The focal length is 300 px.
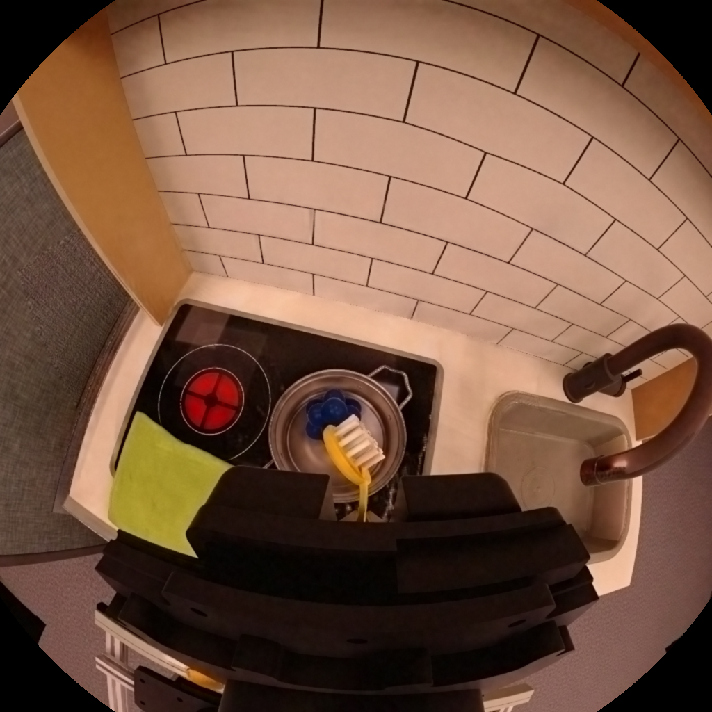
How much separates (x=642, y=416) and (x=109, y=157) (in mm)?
615

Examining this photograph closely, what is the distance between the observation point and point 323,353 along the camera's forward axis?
0.856ft

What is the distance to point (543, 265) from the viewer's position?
18.3cm

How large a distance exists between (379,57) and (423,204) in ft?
0.320

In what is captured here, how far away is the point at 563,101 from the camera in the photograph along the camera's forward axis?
0.266ft

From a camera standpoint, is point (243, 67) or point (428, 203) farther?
point (428, 203)

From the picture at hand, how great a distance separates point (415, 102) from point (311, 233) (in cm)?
12.9

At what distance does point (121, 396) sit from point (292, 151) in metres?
0.262

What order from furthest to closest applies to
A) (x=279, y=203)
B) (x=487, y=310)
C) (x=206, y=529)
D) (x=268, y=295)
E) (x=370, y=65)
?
(x=268, y=295)
(x=487, y=310)
(x=279, y=203)
(x=370, y=65)
(x=206, y=529)

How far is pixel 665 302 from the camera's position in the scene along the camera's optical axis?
0.511ft

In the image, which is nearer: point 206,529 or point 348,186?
point 206,529

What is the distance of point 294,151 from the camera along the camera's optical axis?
0.151m

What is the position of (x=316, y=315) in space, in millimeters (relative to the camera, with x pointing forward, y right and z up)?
(281, -38, 39)

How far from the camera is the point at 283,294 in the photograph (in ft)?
0.942

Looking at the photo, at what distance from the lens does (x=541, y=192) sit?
0.441 ft

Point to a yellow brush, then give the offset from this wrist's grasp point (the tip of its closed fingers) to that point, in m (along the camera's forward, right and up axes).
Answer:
(348, 439), offset (0.007, -0.007, 0.043)

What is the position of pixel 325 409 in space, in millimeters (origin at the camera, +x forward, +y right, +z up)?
(202, -21, -37)

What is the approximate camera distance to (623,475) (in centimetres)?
12.9
